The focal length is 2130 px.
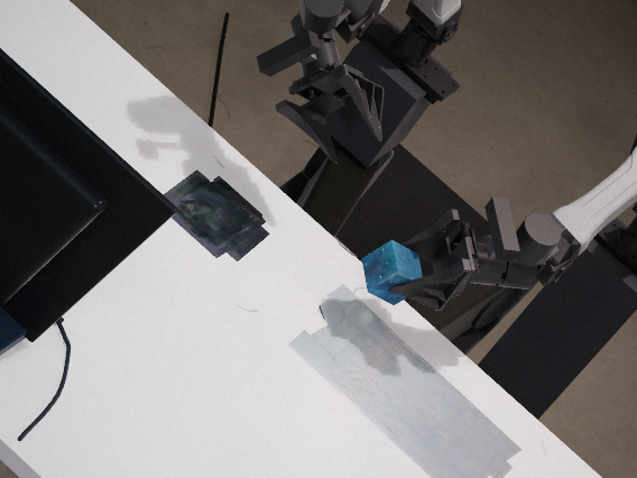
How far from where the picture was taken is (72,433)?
2.633m

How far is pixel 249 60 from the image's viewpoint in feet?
15.595

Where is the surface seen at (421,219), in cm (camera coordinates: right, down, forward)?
(18.6, -3.6, 386.2)

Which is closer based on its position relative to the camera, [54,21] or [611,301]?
[54,21]

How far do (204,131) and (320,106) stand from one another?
0.211 m

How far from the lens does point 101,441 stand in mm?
2649

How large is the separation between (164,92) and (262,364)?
1.704 feet

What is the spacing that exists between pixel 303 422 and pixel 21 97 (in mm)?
620

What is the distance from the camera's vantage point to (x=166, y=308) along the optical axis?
2877 millimetres

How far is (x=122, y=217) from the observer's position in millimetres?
2538

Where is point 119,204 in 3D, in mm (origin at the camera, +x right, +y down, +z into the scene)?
(-237, -41, 2533)

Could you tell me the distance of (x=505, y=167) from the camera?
4.977 m

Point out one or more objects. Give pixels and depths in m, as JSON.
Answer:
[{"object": "blue cube", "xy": [405, 268], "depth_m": 2.983}]

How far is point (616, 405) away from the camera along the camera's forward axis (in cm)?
456.1

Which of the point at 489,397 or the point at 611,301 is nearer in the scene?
the point at 489,397

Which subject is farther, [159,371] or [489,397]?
[489,397]

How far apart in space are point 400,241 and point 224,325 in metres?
0.922

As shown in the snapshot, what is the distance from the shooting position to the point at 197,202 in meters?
3.064
